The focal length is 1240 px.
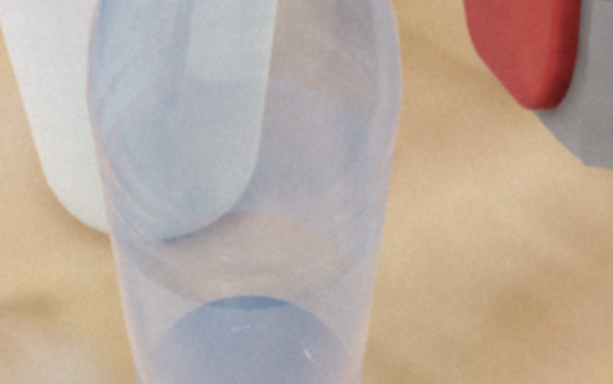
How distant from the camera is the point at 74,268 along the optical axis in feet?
1.231

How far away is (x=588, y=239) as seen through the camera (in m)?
0.387

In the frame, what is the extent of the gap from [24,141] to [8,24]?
0.308 ft

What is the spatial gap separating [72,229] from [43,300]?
0.086ft

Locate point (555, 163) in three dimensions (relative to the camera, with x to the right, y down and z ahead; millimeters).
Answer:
(80, -9, 403)

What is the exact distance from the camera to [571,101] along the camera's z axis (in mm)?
114

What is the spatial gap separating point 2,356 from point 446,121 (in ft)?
0.531

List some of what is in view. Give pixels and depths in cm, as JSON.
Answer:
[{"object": "clear bottle", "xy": [293, 168], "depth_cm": 20.8}]

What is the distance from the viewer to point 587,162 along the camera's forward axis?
0.372 ft

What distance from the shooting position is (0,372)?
35.5 centimetres

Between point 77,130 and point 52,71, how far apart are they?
0.024 meters

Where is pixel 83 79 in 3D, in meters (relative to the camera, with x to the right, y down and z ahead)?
(-0.056, -0.029, 0.311)

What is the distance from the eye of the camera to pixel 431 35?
1.423 ft

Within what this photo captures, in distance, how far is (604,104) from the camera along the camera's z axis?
111 millimetres

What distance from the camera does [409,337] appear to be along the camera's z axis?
366 millimetres
